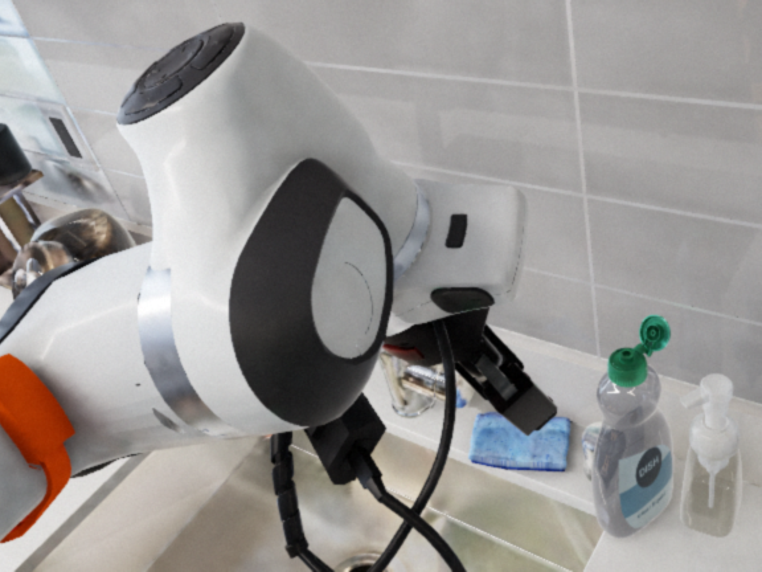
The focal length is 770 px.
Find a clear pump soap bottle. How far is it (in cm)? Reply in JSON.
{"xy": [712, 510], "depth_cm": 71.1}
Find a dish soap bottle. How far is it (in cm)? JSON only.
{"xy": [647, 479], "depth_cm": 71.3}
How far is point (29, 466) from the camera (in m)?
0.316
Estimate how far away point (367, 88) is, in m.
0.747
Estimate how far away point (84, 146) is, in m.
1.144
